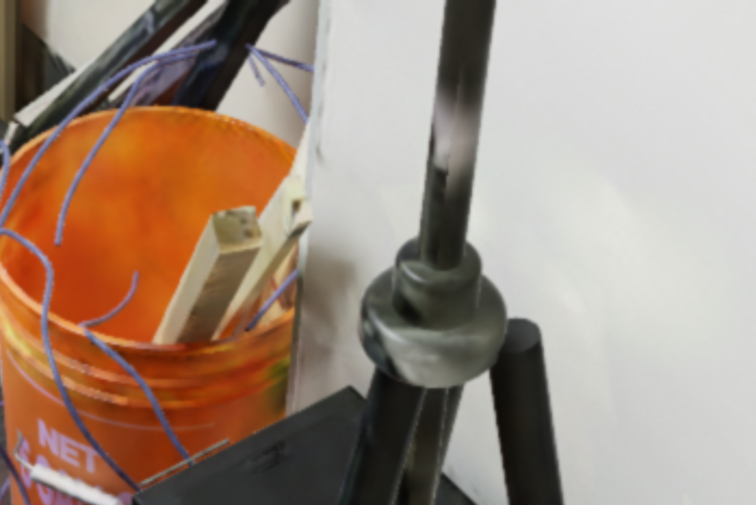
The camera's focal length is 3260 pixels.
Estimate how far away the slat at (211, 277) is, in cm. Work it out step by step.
Real size ≈ 4.4 cm
Edge pixels: (186, 266), (238, 290)
Size in the image = √((238 - 186)² + (290 - 266)²) = 57 px
Depth = focal length × real size / size in the image = 3260 × 4.4 / 57 = 251.6 cm
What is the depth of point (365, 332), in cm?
156.8
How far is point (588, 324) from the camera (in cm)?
225.2
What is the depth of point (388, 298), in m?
1.571
